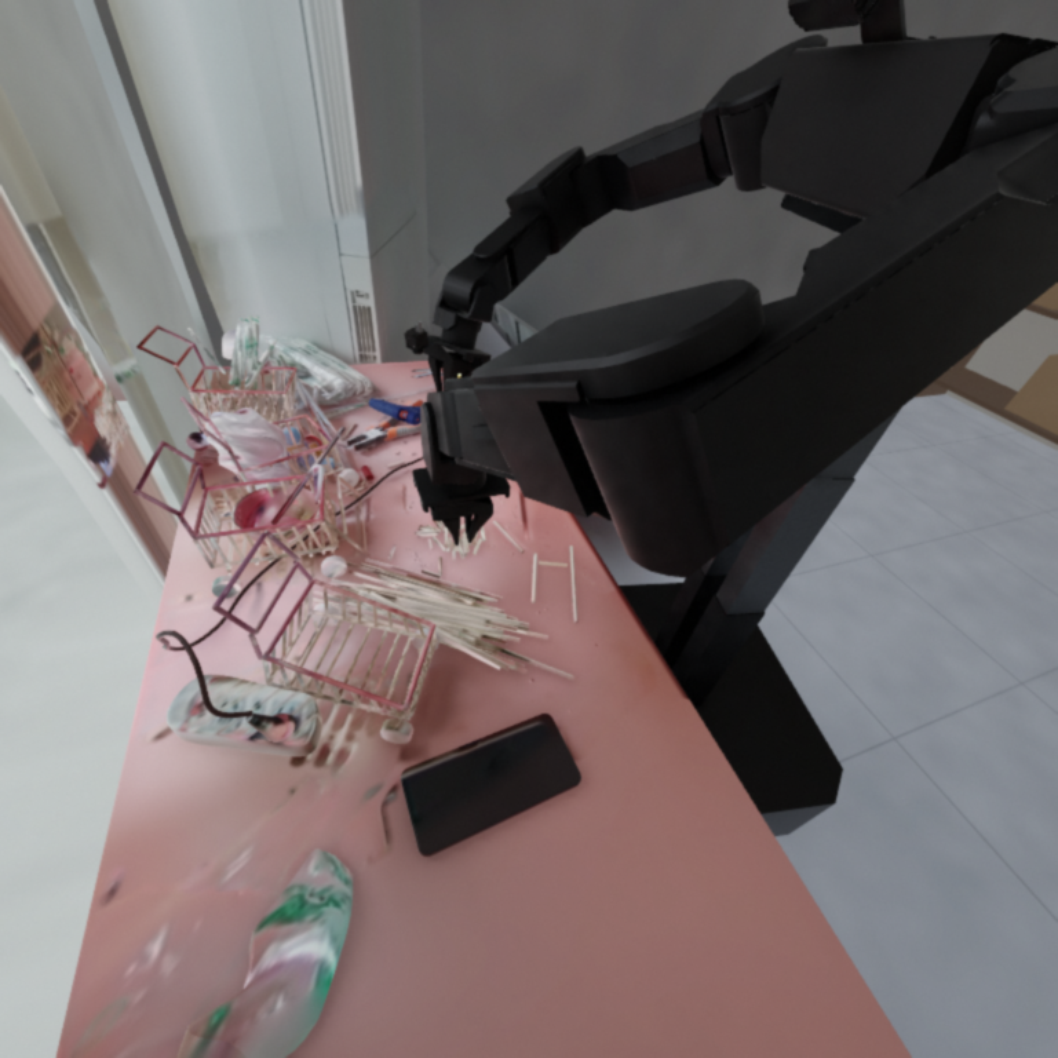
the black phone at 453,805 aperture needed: 7.7 centimeters
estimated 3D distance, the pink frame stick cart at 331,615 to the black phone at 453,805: 23.6 centimeters
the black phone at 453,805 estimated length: 15.8 centimeters
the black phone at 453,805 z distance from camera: 43.4 centimeters
